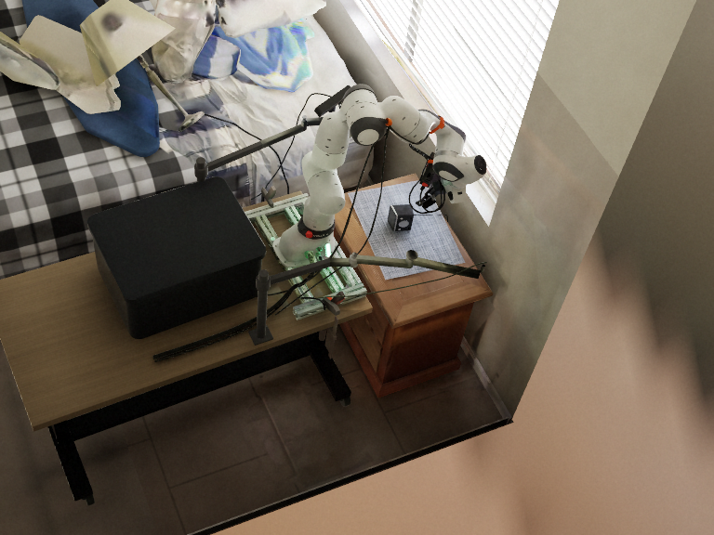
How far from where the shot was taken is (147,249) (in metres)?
3.390

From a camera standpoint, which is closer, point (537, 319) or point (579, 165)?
point (579, 165)

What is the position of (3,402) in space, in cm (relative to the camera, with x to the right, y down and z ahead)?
(-140.5, 53.7, 409.0)

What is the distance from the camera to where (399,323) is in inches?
148.39

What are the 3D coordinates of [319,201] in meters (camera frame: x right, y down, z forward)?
(-0.125, -0.221, 3.416)

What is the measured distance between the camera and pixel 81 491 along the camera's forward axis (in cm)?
375.8

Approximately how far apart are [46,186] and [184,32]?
2.915 feet

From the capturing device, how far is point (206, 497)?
3.930 metres

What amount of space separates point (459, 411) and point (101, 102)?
1953 millimetres

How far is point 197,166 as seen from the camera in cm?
354.5

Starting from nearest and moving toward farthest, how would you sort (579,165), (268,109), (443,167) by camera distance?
(579,165), (443,167), (268,109)

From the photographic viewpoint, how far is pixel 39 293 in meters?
3.547

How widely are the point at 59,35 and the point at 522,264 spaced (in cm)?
225.1

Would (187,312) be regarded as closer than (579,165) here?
No

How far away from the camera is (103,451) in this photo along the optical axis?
4.003m

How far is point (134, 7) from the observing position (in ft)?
13.089

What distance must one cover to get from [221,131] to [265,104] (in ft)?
0.837
